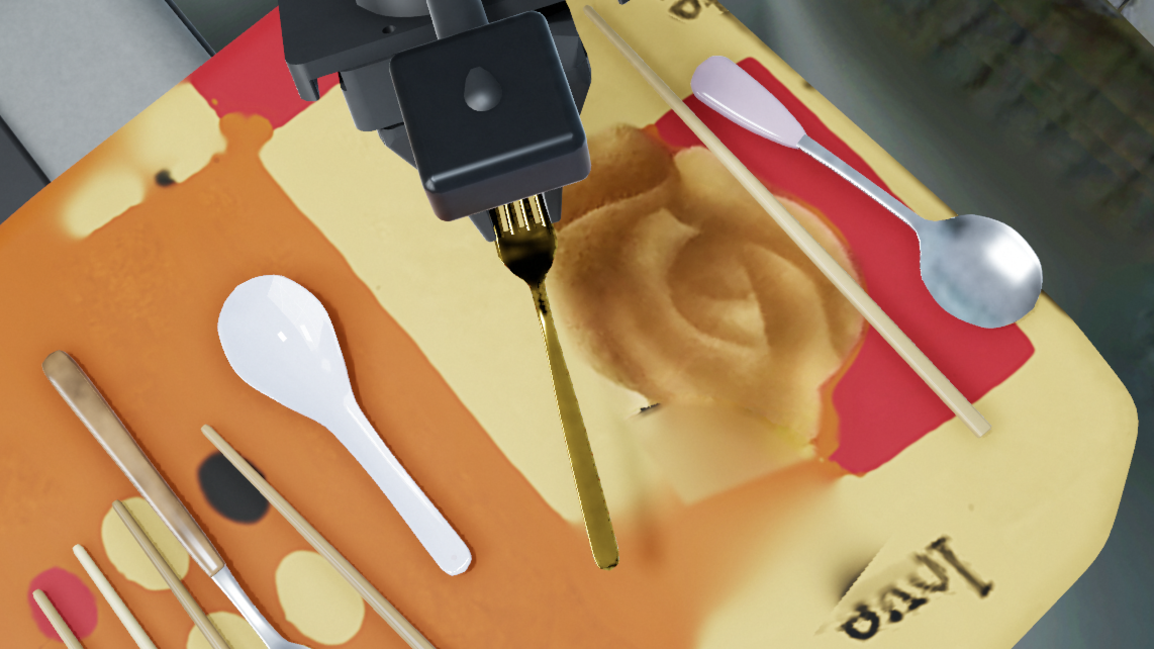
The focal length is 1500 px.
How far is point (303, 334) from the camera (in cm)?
59.4
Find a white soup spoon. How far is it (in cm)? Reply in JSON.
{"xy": [273, 314], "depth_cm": 59.5}
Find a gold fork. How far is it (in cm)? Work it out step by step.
Location: (533, 251)
Opposite edges: (522, 227), (614, 567)
Size in pixels = sqrt((614 - 522)^2 + (567 - 227)^2) = 352 px
Physical size ≈ 11.9 cm
Distance = focal length * physical size / size in pixels = 1500 * 11.9 / 352 = 50.7 cm
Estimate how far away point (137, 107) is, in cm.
102.3
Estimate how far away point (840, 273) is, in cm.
58.1
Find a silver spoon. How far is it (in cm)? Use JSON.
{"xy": [967, 273], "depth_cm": 58.2}
